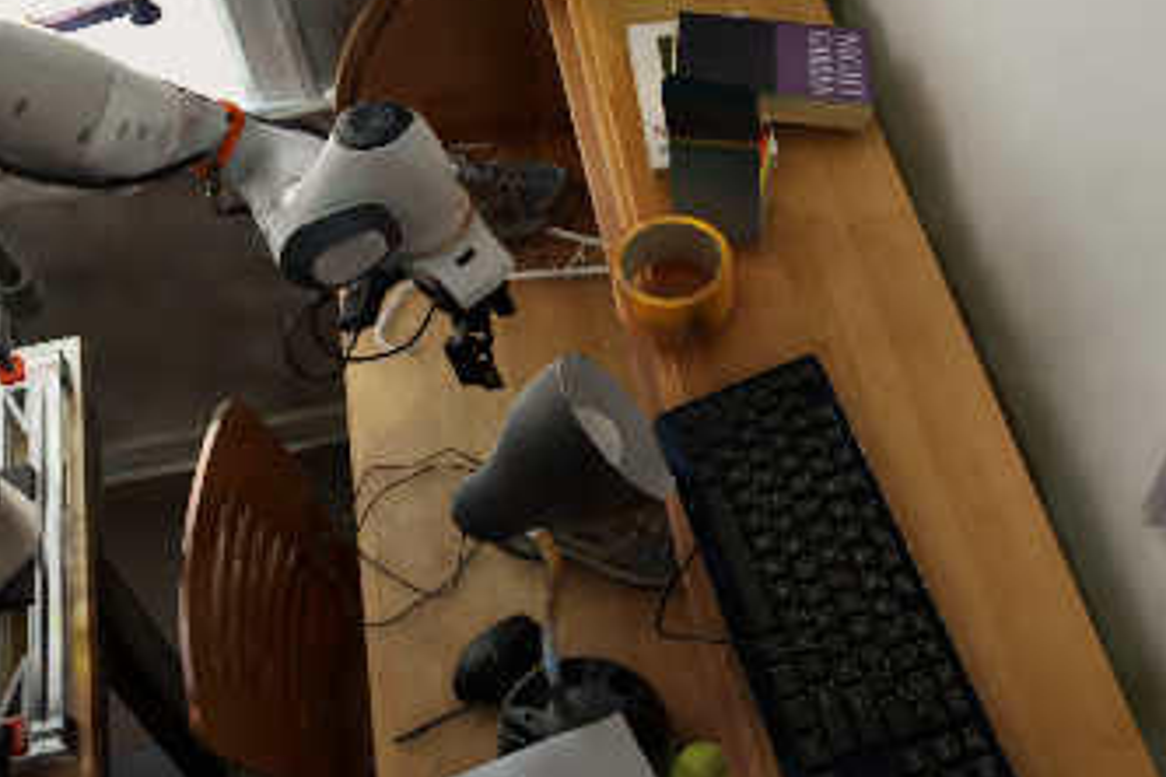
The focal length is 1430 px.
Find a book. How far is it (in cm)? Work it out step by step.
Location: (786, 85)
Opposite edges: (672, 59), (871, 80)
Apparent span = √((871 − 672)² + (80 − 59)²) = 200 px
Actual span ≈ 17.0 cm
Distance from the camera = focal length × actual span ÷ apparent span = 1430 × 17.0 ÷ 200 = 121.5 cm
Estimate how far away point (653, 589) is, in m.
1.459
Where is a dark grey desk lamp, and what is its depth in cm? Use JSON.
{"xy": [547, 481], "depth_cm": 99.0}
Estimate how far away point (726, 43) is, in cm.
126.1
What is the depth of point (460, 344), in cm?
136.7
